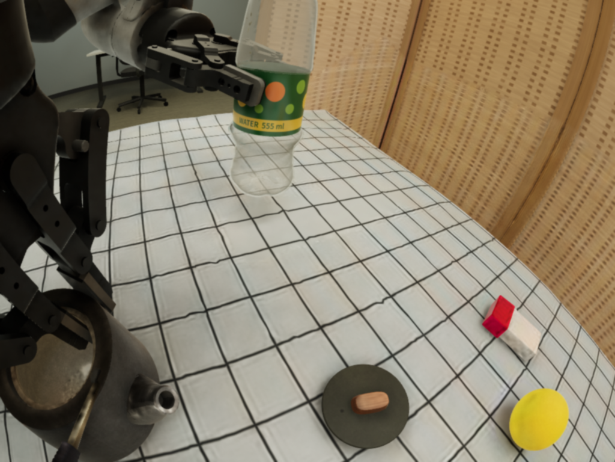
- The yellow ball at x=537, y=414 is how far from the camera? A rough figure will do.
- 12 cm.
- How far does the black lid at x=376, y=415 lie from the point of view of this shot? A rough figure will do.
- 15 cm.
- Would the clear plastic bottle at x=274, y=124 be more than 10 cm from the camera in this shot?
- Yes.
